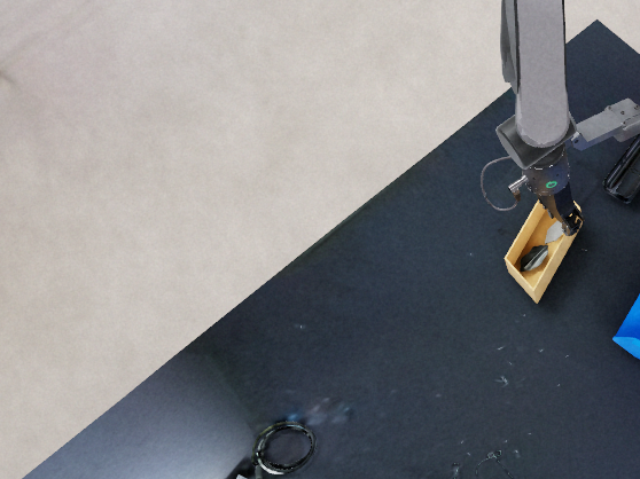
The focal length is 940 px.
depth at the spot at (153,104) (m) ... 2.7
3D distance between the spot at (279,22) and the spot at (342,413) (m) ... 1.6
proximity winner the spot at (638,187) vs the spot at (156,178) ... spot at (638,187)
the spot at (279,22) depth from viewpoint (m) ... 2.7
